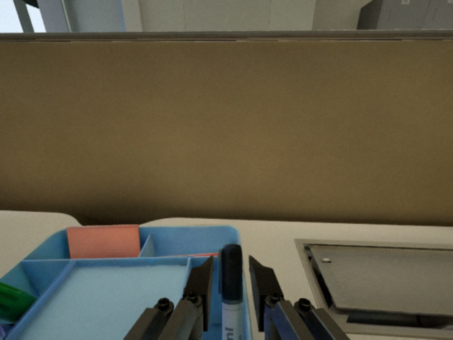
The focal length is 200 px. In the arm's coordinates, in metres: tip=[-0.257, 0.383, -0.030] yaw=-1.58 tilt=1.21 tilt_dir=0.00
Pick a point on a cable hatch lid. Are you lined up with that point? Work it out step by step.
Cable hatch lid: pixel (354, 278)
Going straight down, the gripper lands at: (230, 259)
Gap right in the image ≈ 0.168 m
Gap up in the image ≈ 0.067 m (measured parallel to the ground, though from here the point appears below the landing spot)
Image right, in the arm's axes = (cos(yaw), sin(yaw)) = (cos(-1.58), sin(-1.58)) = (-0.009, -1.000)
Image up, in the arm's axes = (-sin(yaw), cos(yaw)) = (1.000, -0.009)
Move = gap right × image right + gap up × image up = 0.168 × (-0.009, -1.000) + 0.067 × (1.000, -0.009) = (0.065, -0.169) m
New position = tip + move = (-0.257, 0.383) + (0.065, -0.169) = (-0.192, 0.214) m
Length of the move = √(0.065² + (-0.169)²) = 0.181 m
Lined up (within 0.02 m)? 0.181 ≥ 0.02, so no
